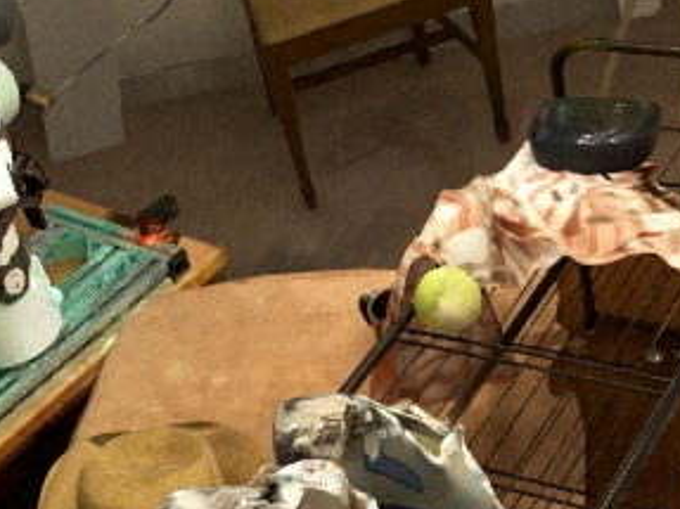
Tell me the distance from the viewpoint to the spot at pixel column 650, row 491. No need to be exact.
about 2.0 m
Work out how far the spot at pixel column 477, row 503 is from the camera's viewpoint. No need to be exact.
about 1.4 m
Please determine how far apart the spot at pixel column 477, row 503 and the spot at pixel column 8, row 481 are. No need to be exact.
about 1.0 m
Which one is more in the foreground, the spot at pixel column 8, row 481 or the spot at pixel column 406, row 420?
the spot at pixel column 406, row 420
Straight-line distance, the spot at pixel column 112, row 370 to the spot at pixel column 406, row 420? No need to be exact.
about 0.9 m
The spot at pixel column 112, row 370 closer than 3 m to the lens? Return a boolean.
true
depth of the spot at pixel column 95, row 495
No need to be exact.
about 1.9 m
